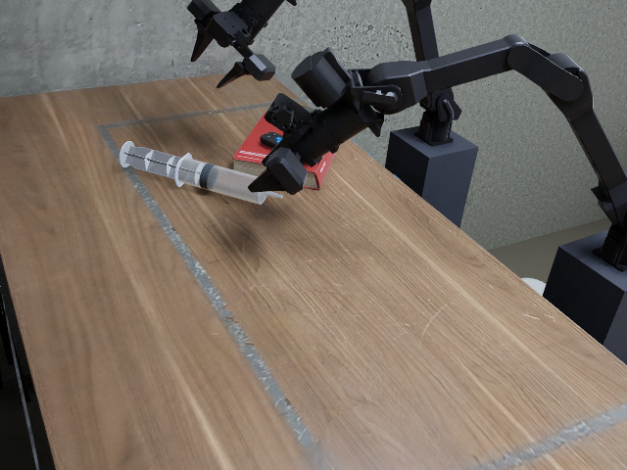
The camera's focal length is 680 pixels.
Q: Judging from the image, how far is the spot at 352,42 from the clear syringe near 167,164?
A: 86.2 cm
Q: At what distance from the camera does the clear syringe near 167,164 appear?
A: 123.3 cm
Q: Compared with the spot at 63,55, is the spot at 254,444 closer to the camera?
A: yes
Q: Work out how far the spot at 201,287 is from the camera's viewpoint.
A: 101.0 cm
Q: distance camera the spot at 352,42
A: 189.5 cm
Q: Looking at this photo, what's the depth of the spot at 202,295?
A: 99.5 cm
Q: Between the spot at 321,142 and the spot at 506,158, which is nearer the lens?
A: the spot at 321,142
